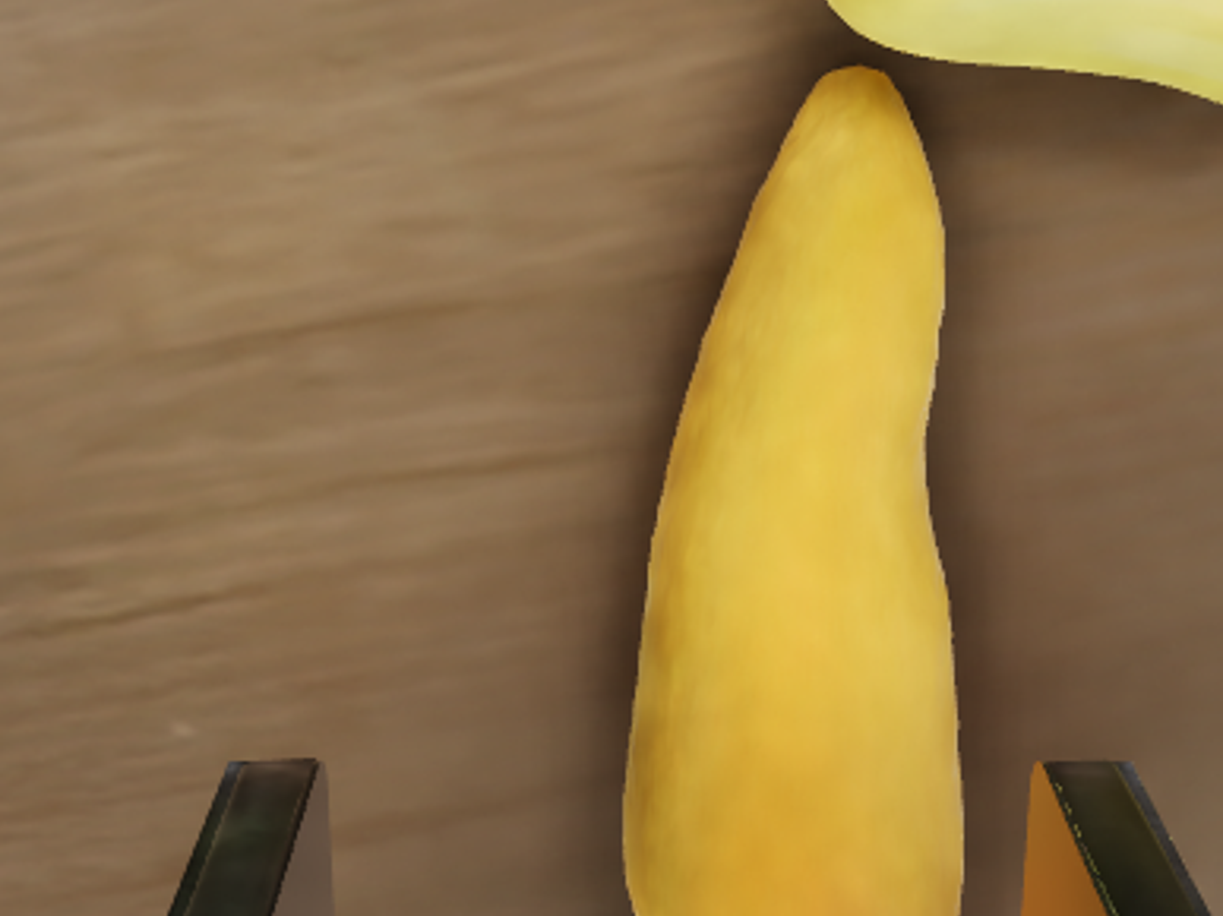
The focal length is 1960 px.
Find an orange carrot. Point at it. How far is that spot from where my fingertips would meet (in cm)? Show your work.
Where the fingertips would meet: at (675, 837), depth ~ 16.0 cm
Orange carrot: at (848, 699), depth ~ 21.1 cm
Forward = object depth - fingertip depth = 21.1 - 16.0 = 5.1 cm
Right of the fingertips ~ 2.0 cm
Down from the fingertips ~ -0.5 cm
Straight-line distance = sqrt(forward**2 + right**2 + down**2) = sqrt(5.1**2 + 2.0**2 + (-0.5)**2) = 5.5 cm
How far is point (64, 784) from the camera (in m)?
0.249
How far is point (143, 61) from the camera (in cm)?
22.0
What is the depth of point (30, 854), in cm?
25.2
